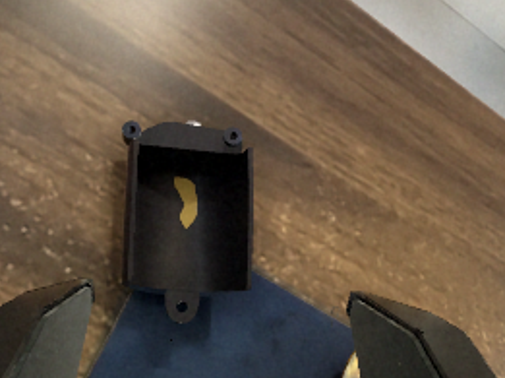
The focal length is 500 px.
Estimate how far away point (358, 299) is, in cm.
10.2
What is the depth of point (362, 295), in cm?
10.1
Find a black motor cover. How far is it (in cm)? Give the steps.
Pixel: (169, 239)
Edges: (187, 122), (187, 321)
Apparent size = 321 - 122 = 199 px
Real size ~ 5.9 cm
Distance from the camera = focal length * real size / apparent size = 500 * 5.9 / 199 = 14.8 cm
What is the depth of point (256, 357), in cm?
16.1
